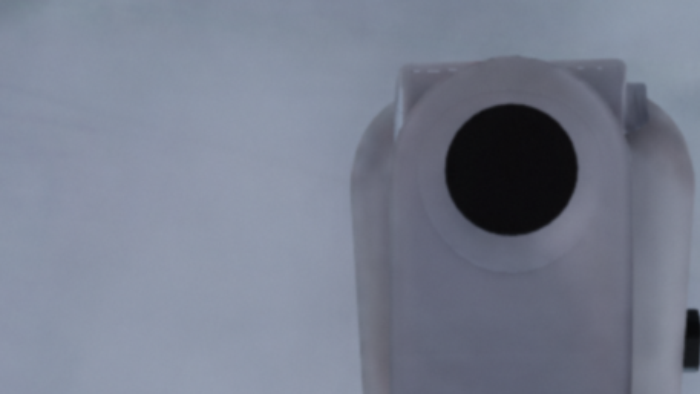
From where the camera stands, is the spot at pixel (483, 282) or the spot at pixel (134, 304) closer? the spot at pixel (483, 282)
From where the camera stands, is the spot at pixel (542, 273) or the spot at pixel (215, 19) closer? the spot at pixel (542, 273)
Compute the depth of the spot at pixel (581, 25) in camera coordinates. 0.197 meters
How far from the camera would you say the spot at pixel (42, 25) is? 0.205 meters
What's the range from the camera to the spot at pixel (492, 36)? 0.199 meters
